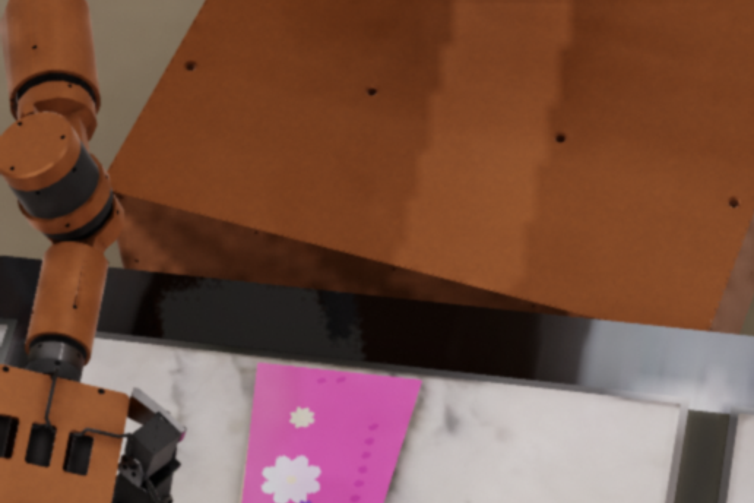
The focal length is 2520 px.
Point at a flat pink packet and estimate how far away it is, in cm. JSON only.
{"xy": [349, 439], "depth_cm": 207.7}
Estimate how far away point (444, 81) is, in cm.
237.7
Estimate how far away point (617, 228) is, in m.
2.272
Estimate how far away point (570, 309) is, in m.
2.221
